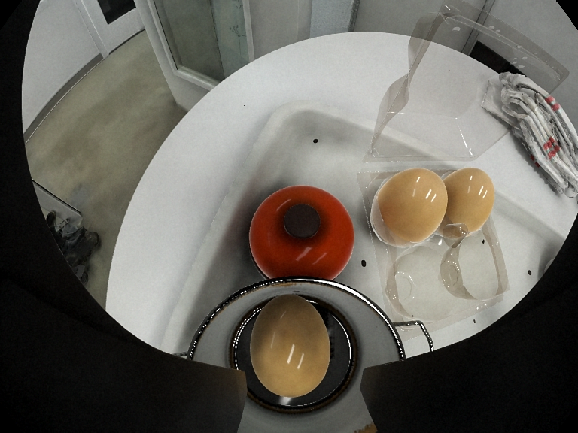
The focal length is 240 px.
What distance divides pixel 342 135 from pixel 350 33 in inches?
10.44

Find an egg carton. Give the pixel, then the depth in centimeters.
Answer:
(439, 123), 13.7 centimeters

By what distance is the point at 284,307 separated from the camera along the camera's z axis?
11.3cm

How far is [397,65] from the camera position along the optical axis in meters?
0.268

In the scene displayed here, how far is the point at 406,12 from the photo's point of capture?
0.446 m

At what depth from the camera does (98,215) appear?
0.950 meters

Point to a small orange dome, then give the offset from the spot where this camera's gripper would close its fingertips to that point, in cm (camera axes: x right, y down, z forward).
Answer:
[280, 240], offset (-1.1, -5.2, 5.1)

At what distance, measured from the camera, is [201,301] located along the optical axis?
0.132 meters

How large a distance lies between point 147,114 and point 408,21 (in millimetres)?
1447

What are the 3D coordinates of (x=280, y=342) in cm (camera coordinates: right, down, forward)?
(-0.4, 6.0, 10.2)

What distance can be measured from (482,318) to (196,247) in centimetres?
24.7

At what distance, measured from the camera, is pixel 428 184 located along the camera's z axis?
110mm

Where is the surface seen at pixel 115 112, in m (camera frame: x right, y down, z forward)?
(-1.222, -0.734, 1.241)

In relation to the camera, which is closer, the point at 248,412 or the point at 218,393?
the point at 218,393

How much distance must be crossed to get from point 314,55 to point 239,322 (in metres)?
0.320

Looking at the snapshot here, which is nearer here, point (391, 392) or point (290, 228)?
point (391, 392)

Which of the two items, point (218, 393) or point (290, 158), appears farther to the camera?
point (290, 158)

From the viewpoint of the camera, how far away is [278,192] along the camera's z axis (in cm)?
14.5

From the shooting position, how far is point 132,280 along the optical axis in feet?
0.523
